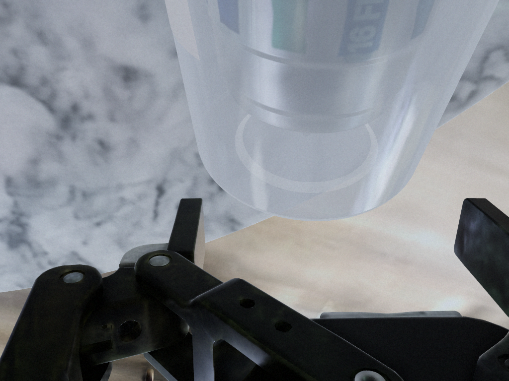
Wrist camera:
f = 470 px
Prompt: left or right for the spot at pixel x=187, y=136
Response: left

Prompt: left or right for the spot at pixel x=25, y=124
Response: left

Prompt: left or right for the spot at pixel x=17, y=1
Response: left

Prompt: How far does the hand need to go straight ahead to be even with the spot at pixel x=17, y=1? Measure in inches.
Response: 2.1in

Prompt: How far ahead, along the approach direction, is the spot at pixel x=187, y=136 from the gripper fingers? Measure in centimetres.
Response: 7.8cm

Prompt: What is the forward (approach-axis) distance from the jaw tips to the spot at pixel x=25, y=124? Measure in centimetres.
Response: 7.5cm

